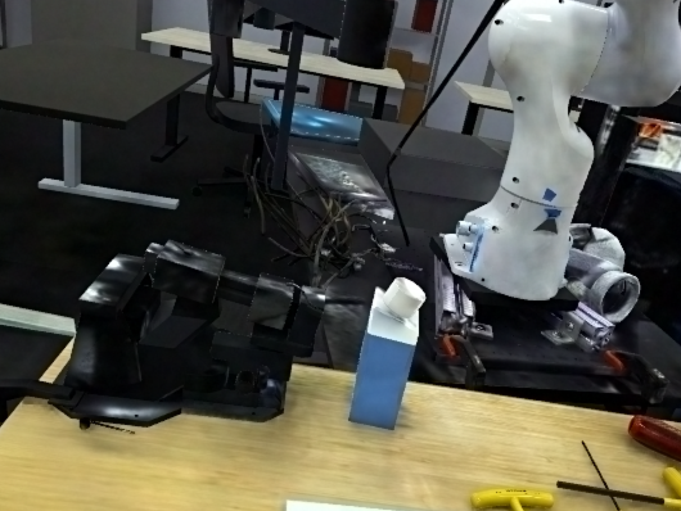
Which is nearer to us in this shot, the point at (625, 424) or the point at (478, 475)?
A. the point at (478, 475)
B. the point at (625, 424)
A. the point at (478, 475)
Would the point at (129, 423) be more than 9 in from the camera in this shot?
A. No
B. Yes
B. Yes
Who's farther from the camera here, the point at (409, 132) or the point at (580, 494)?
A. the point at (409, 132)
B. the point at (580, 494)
A. the point at (409, 132)
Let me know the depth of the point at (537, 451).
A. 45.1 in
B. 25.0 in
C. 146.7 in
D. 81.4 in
B. 25.0 in
